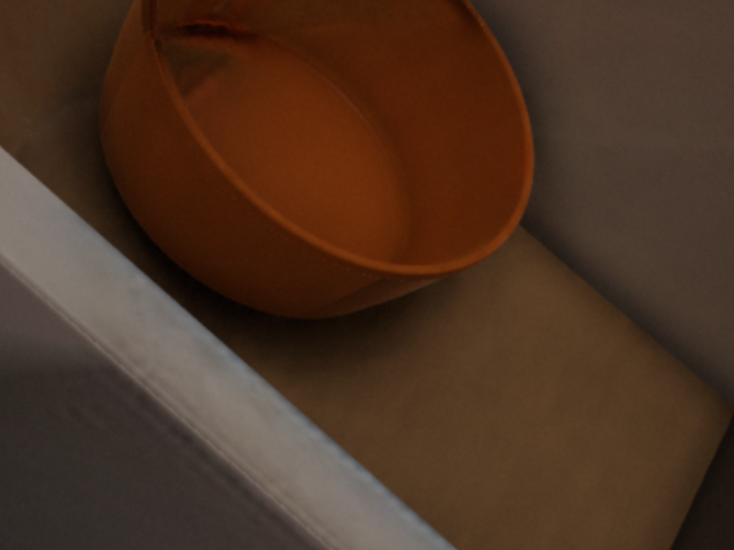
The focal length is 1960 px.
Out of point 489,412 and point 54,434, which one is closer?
point 54,434

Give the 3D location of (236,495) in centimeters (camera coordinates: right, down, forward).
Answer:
(-1.5, 2.5, 22.6)

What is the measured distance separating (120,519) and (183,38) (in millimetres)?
146

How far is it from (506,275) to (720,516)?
0.208 ft

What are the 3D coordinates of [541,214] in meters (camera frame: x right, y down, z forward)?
(0.035, -0.012, 0.391)

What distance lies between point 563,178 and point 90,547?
165 millimetres

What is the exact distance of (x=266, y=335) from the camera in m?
0.342

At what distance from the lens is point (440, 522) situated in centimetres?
34.0

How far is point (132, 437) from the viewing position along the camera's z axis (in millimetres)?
228

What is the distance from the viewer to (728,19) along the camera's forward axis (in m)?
0.346

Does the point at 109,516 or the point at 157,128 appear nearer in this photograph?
the point at 109,516

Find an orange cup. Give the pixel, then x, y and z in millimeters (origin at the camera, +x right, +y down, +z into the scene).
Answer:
[255,90], at (-21, -35, 368)

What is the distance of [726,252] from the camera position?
0.377 metres

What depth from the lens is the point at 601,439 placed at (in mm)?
371

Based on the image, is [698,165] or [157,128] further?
[698,165]

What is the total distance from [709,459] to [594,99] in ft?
0.247

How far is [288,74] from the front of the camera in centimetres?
37.5

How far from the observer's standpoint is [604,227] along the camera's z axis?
1.267 ft
